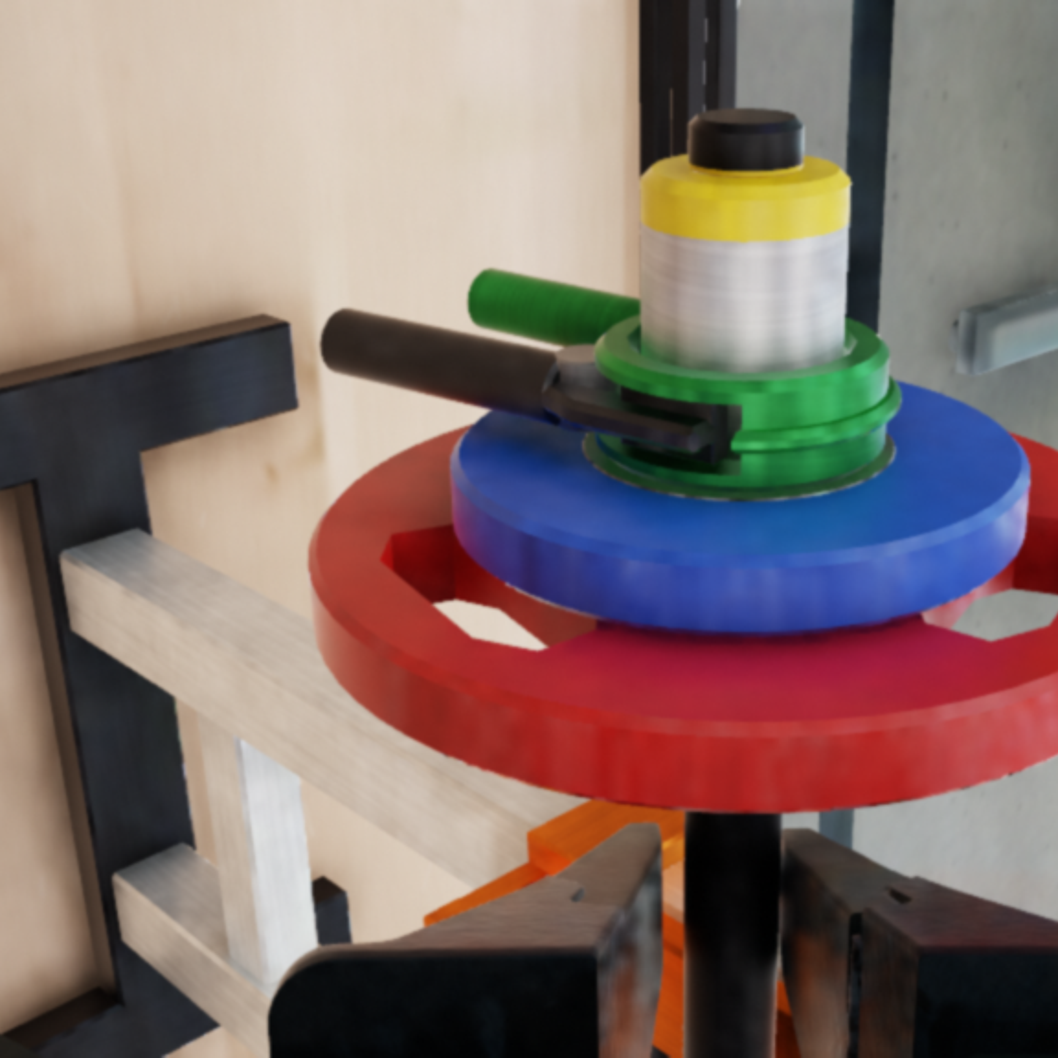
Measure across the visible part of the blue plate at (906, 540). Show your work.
Real size ≈ 5.9 cm
Edges: (456, 536), (1028, 494)
Size in pixels = sqrt((1028 - 456)^2 + (536 - 494)^2) = 574 px
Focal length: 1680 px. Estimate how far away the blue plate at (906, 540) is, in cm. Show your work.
Depth = focal length * real size / size in pixels = 1680 * 5.9 / 574 = 17.3 cm
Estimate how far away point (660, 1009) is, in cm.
24.2
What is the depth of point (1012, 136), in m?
2.06
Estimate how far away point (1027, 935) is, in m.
0.15
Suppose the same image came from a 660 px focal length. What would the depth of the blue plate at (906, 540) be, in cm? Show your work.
Depth = focal length * real size / size in pixels = 660 * 5.9 / 574 = 6.8 cm
